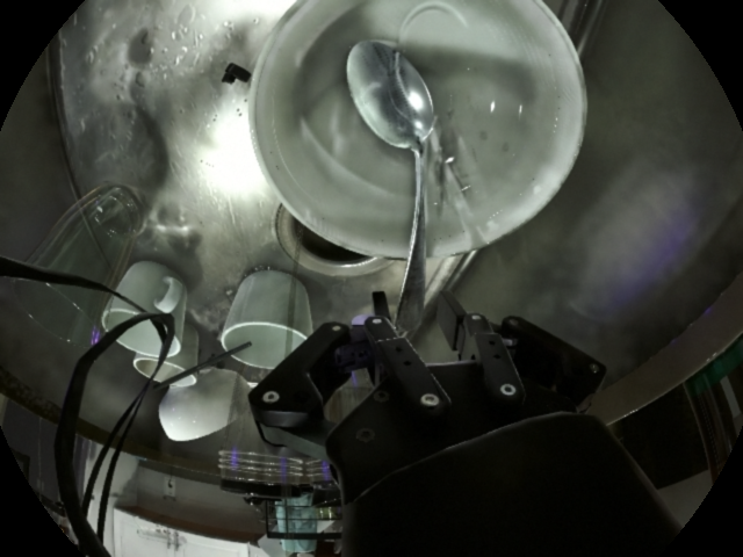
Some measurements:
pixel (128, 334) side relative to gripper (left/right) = left
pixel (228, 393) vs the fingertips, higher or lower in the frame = lower
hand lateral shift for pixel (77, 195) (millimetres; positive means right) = -293
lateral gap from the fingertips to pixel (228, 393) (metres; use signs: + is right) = -0.215
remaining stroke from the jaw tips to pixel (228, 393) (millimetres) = 98
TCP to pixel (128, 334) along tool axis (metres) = 0.035
